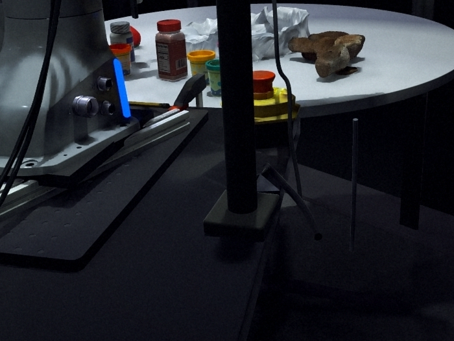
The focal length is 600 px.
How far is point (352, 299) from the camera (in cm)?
161.0
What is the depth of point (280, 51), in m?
1.26
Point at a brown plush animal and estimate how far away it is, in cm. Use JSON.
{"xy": [336, 44], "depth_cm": 109.2}
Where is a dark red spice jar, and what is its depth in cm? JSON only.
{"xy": [169, 53], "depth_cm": 109.2}
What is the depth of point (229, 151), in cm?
56.2
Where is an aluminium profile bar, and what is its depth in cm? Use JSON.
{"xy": [159, 133], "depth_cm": 77.0}
